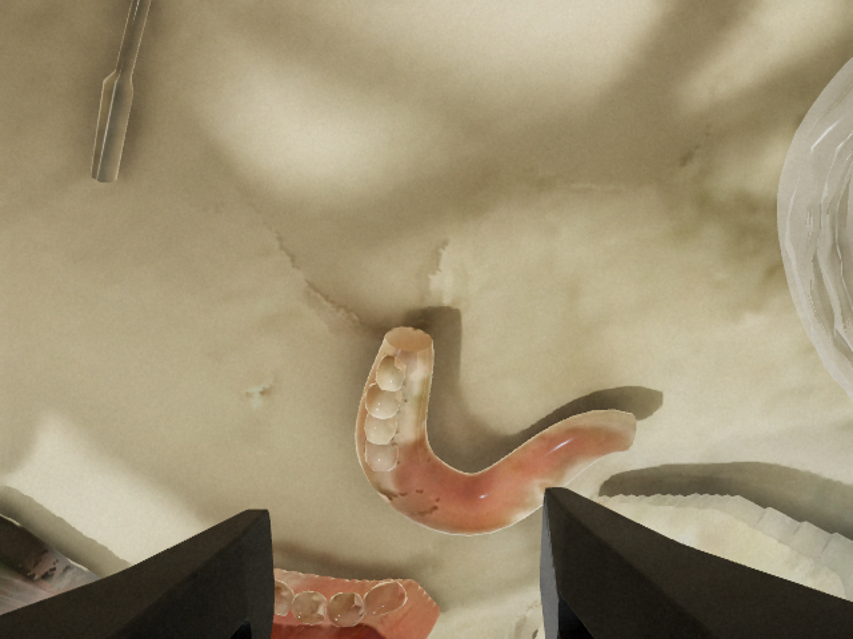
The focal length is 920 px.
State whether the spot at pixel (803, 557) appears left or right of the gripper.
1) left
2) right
2
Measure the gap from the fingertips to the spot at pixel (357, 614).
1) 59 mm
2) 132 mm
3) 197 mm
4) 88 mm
4
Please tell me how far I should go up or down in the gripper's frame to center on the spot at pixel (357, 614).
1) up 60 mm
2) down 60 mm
2
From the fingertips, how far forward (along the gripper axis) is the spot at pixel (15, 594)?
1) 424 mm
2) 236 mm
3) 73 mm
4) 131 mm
3
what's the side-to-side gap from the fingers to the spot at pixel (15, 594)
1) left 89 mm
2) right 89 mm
1
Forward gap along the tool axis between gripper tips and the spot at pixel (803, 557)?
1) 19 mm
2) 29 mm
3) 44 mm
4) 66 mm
4
